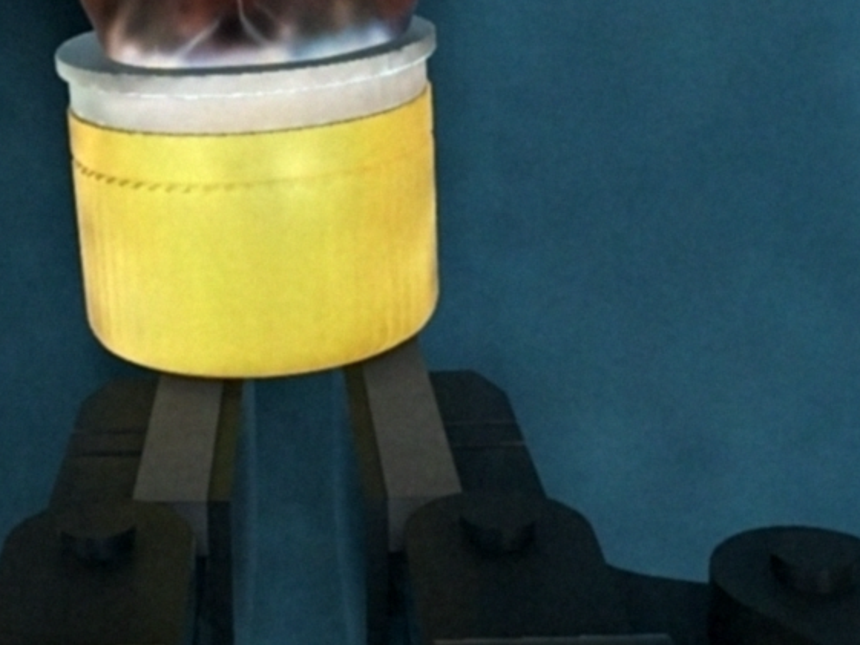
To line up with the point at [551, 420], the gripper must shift right.
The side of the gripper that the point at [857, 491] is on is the right.
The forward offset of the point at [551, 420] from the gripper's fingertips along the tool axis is 31 mm.
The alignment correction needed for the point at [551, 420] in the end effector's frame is 27 mm right and 11 mm down.
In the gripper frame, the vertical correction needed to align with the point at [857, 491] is 19 mm down.
